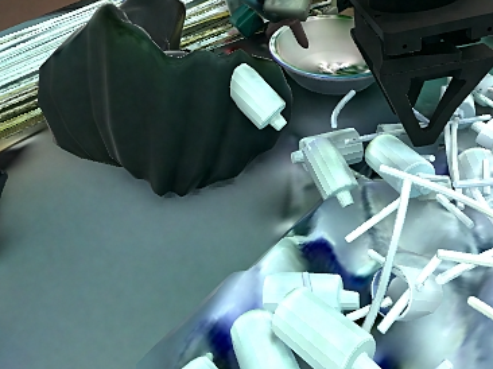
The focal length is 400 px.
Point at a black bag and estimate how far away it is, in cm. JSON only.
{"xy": [84, 97], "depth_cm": 31.6}
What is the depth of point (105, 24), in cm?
27.7
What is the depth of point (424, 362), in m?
0.183
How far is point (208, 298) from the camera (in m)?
0.234
